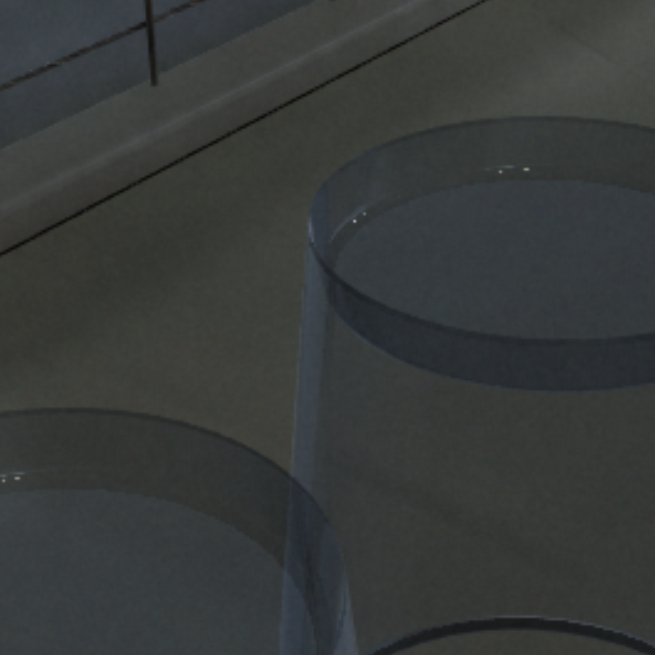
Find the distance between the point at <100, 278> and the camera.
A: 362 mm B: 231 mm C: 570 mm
A

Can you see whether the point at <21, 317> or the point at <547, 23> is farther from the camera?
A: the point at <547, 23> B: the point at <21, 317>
A

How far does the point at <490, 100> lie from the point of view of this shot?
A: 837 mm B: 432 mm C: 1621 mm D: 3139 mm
B

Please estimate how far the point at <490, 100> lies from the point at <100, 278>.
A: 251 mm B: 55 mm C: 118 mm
C

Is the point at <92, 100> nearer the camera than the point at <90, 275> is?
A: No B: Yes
A

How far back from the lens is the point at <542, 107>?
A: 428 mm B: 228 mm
A

